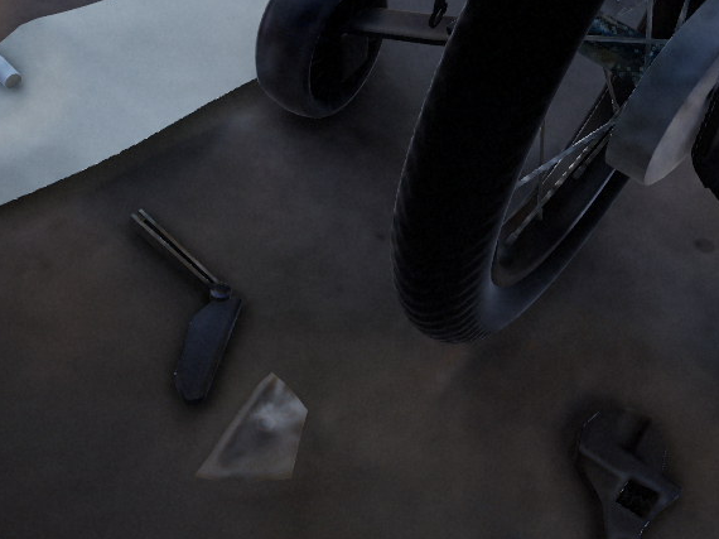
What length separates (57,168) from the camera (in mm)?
627

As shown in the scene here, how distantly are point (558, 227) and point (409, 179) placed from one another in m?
0.214

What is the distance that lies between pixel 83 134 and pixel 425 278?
29.8cm

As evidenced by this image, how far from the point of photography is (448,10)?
0.789 meters

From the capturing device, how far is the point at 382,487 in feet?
1.779

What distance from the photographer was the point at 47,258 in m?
0.606

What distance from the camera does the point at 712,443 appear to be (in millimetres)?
583

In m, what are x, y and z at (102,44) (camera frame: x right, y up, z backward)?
(-0.171, 0.150, -0.699)

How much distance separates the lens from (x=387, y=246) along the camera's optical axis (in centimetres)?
64.1

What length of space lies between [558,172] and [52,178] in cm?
30.3

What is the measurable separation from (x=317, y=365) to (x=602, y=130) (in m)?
0.203

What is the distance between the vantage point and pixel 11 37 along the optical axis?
0.694m

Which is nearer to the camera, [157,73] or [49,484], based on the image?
[49,484]

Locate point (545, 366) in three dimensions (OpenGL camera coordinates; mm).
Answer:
(109, -57, -601)

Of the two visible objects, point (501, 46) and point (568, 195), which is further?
point (568, 195)

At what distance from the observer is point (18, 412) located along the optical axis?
1.786ft

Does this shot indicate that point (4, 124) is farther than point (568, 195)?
Yes
